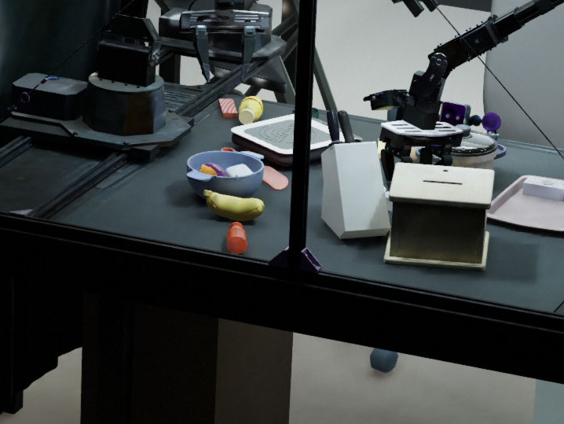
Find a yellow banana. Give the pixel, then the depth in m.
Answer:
(236,210), 4.582 m

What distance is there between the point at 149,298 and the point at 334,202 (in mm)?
317

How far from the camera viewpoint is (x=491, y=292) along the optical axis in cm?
437.1

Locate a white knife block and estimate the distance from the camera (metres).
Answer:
(361, 208), 4.524 metres

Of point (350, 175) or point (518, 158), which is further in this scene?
point (518, 158)

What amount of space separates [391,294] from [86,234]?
1.584 feet

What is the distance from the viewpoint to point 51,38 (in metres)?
5.035

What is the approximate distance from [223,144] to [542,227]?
24.14 inches

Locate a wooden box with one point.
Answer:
(421,216)

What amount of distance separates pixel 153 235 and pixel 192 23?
0.660 metres

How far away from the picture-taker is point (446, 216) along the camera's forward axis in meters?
4.426

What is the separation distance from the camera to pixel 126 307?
523.9 cm

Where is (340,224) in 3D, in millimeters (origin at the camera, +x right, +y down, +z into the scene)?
(89, 19, 4526)

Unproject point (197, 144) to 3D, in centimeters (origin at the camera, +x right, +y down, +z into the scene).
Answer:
(-13.9, -11.1, 492.4)

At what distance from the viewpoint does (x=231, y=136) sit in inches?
195.62

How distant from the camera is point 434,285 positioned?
438.5cm

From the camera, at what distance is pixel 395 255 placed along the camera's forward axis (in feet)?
14.620

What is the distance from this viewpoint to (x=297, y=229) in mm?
4356

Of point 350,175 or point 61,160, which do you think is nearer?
point 350,175

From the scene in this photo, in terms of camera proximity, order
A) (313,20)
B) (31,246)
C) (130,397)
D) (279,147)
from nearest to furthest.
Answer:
(313,20) < (31,246) < (279,147) < (130,397)
